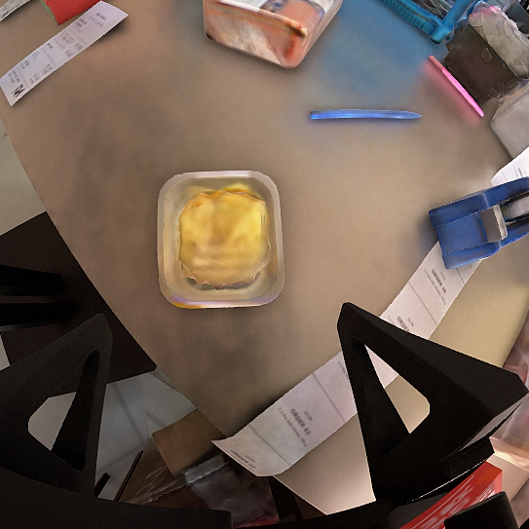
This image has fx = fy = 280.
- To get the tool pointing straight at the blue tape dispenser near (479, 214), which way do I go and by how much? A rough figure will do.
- 21 centimeters right; 2 centimeters up
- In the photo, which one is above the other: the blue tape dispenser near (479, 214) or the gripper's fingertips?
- the blue tape dispenser near (479, 214)
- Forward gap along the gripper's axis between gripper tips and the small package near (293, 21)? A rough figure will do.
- 18 centimeters
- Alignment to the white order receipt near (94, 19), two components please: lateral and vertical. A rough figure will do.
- 16 centimeters left; 21 centimeters up
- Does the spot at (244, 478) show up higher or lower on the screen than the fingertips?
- lower
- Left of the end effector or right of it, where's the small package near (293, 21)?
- right
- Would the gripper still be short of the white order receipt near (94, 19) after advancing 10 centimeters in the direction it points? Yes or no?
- yes
